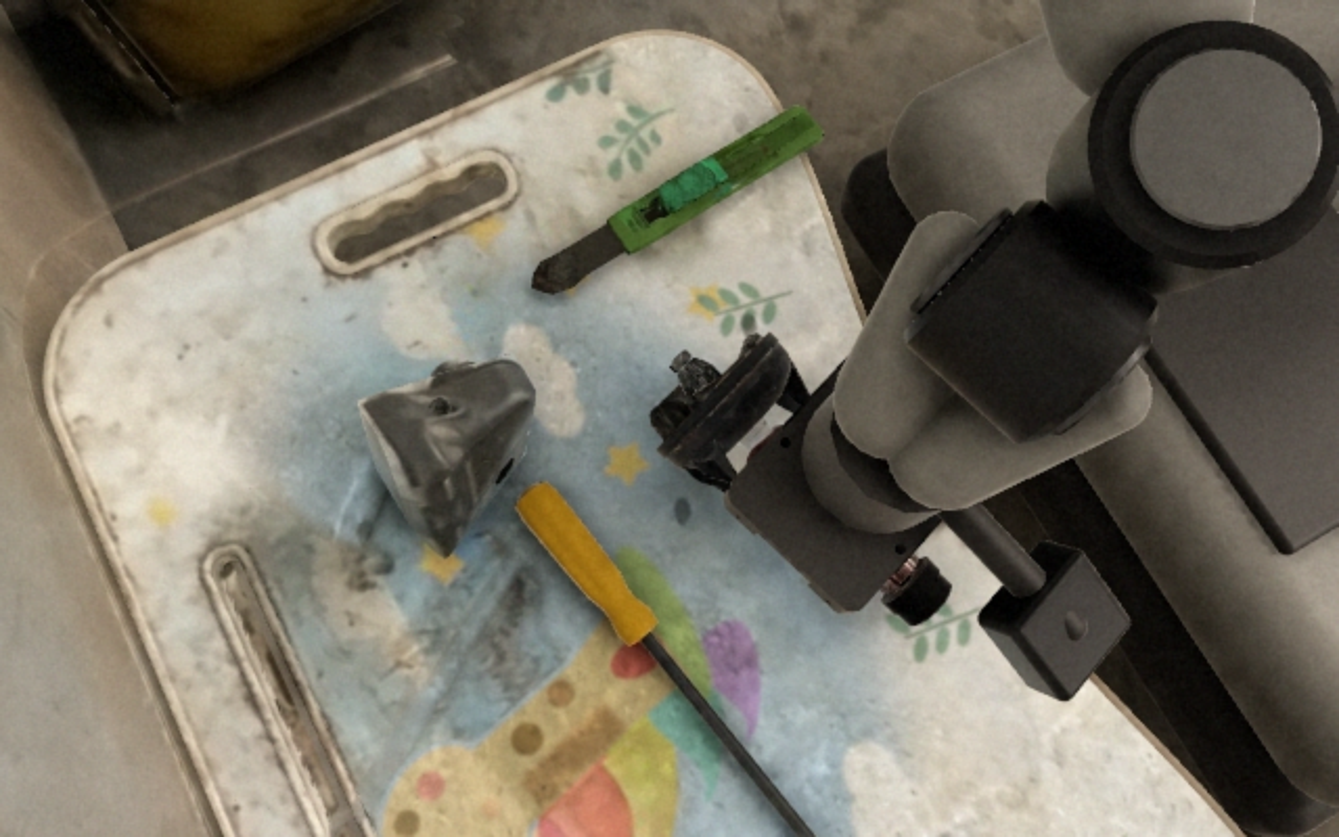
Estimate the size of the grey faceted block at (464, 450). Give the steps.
Real span ≈ 7.2 cm
Edges: (387, 485), (531, 421)
Span in the image = √((531 - 387)² + (485 - 421)²) = 158 px
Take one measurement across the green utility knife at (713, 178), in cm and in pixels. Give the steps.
Real span ≈ 17.3 cm
Edges: (533, 288), (813, 118)
Span in the image = √((813 - 533)² + (288 - 118)²) = 328 px
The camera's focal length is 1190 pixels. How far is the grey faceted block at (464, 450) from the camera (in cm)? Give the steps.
Distance = focal length × real span / span in the image = 1190 × 7.2 / 158 = 54.2 cm
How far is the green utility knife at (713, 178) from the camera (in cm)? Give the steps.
Distance = focal length × real span / span in the image = 1190 × 17.3 / 328 = 62.8 cm
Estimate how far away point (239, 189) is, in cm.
87.2
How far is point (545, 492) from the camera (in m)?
0.542
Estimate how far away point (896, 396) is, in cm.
37.1
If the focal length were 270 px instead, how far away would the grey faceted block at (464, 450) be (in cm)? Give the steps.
Distance = focal length × real span / span in the image = 270 × 7.2 / 158 = 12.3 cm
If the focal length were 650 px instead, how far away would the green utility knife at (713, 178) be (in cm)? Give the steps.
Distance = focal length × real span / span in the image = 650 × 17.3 / 328 = 34.3 cm
